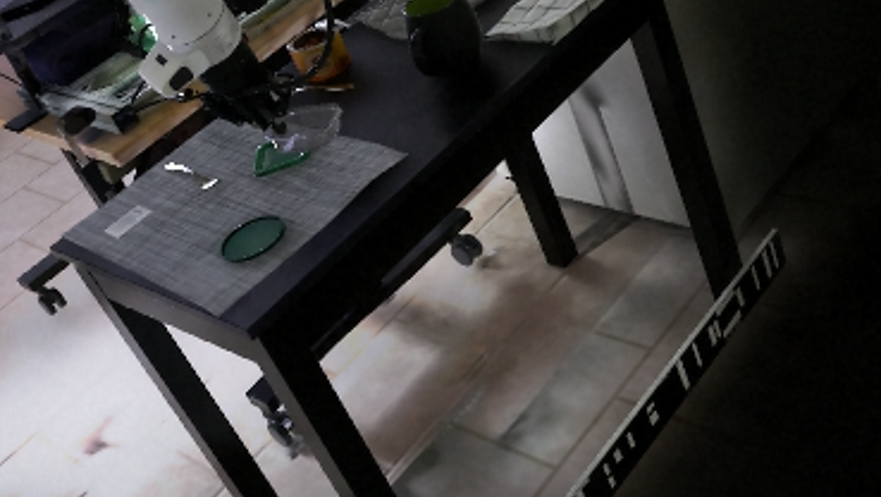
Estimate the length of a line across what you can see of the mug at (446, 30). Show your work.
Real size ≈ 10.9 cm
Edge pixels: (408, 39), (479, 23)
Size in pixels = √((479 - 408)² + (39 - 23)²) = 73 px
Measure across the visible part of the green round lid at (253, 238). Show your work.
Real size ≈ 8.8 cm
Edge pixels: (222, 254), (283, 223)
Size in pixels = √((283 - 222)² + (254 - 223)²) = 68 px
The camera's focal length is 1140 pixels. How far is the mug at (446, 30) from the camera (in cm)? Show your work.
Depth = focal length × real size / size in pixels = 1140 × 10.9 / 73 = 170.2 cm
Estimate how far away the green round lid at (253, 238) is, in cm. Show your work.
Depth = focal length × real size / size in pixels = 1140 × 8.8 / 68 = 147.5 cm
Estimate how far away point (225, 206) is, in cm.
157.3
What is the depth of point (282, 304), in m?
1.347
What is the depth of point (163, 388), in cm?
177.6
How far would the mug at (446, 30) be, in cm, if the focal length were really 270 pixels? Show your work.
Depth = focal length × real size / size in pixels = 270 × 10.9 / 73 = 40.3 cm
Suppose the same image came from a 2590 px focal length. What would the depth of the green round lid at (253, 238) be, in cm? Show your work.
Depth = focal length × real size / size in pixels = 2590 × 8.8 / 68 = 335.2 cm
